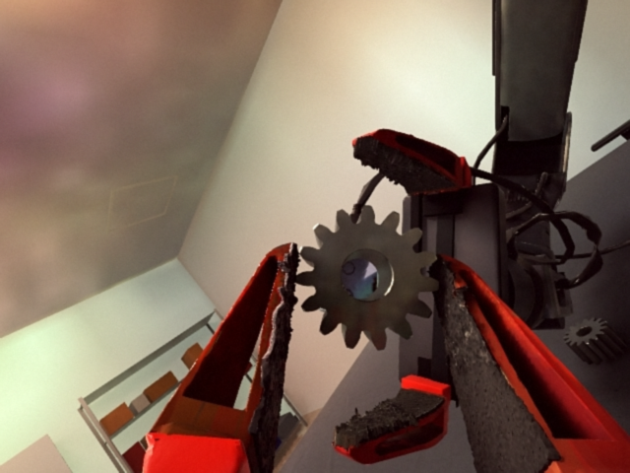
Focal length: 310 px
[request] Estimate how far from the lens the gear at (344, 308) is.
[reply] 3.5 inches
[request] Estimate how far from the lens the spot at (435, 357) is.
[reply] 6.1 inches
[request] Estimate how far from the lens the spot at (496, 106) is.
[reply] 15.6 inches
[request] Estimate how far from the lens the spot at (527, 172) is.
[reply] 16.2 inches
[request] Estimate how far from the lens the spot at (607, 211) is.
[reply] 21.9 inches
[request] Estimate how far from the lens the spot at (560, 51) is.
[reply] 12.9 inches
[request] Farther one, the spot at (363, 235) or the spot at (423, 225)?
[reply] The spot at (423, 225)
